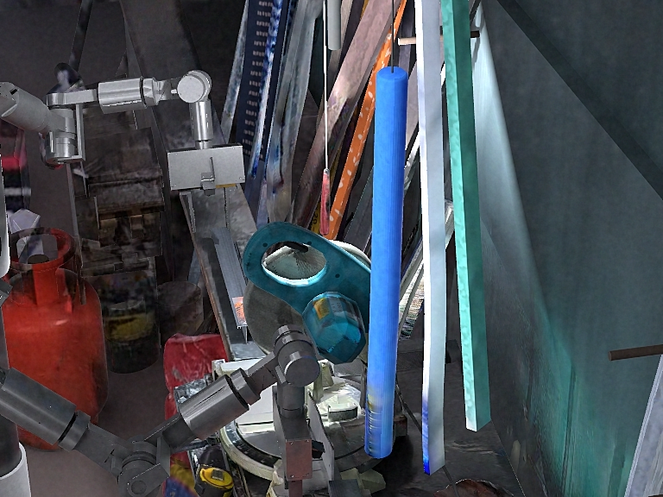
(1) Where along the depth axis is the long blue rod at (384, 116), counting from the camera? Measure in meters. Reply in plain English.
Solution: The long blue rod at (384, 116) sits about 2.34 metres away.
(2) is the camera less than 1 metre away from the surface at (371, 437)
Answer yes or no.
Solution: No
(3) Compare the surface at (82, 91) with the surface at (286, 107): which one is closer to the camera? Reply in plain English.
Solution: Should be the surface at (82, 91).
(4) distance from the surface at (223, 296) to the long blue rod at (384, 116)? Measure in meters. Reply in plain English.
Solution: Somewhere around 1.41 metres.
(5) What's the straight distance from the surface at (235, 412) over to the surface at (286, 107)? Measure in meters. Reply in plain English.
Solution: That's roughly 1.85 metres.
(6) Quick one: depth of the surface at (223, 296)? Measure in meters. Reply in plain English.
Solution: Approximately 3.69 metres.
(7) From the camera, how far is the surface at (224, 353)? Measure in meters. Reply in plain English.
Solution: It's roughly 3.93 metres from the lens.
